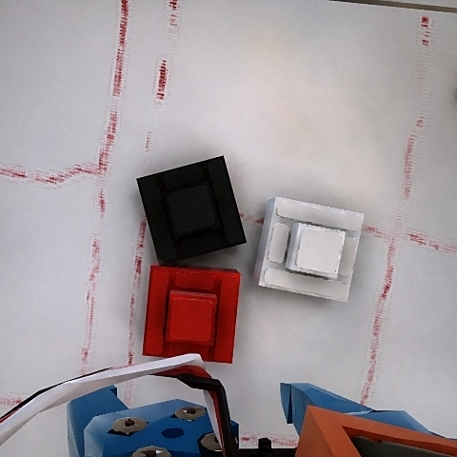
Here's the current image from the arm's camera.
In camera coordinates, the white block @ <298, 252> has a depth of seventeen centimetres.
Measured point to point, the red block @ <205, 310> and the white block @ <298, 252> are four centimetres apart.
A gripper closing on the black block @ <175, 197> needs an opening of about three centimetres.
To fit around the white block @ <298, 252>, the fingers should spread three centimetres.
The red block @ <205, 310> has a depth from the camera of seventeen centimetres.
